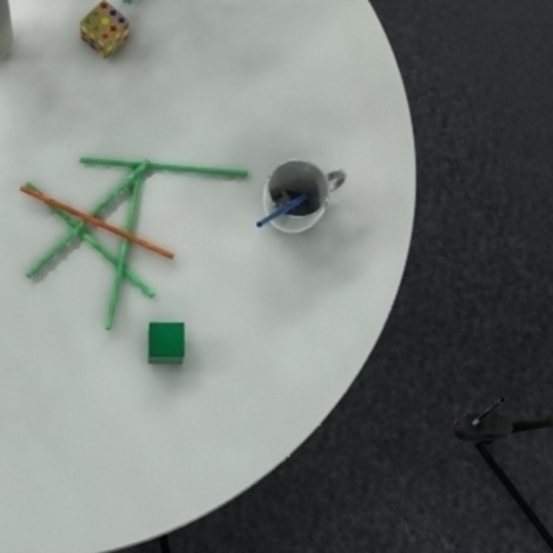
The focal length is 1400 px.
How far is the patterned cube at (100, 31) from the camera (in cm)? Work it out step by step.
Real span ≈ 7.0 cm
Opposite edges: (88, 44), (120, 12)
Span in the image = √((120 − 88)² + (44 − 12)²) = 45 px
Distance = focal length × real span ÷ span in the image = 1400 × 7.0 ÷ 45 = 217.8 cm
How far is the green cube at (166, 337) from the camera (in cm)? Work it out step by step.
Real span ≈ 5.9 cm
Opposite edges: (166, 322), (166, 363)
Span in the image = 363 − 322 = 41 px
Distance = focal length × real span ÷ span in the image = 1400 × 5.9 ÷ 41 = 201.5 cm
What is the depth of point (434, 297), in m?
2.788
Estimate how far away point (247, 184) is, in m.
2.066
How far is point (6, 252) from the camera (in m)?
2.016
